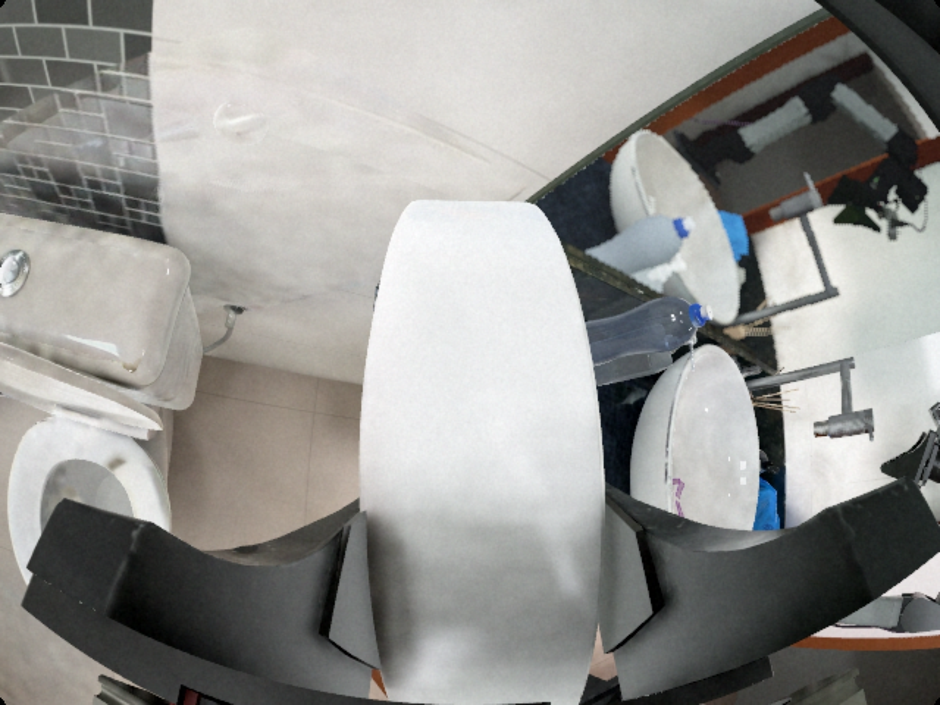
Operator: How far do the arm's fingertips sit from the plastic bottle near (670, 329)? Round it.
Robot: 36cm
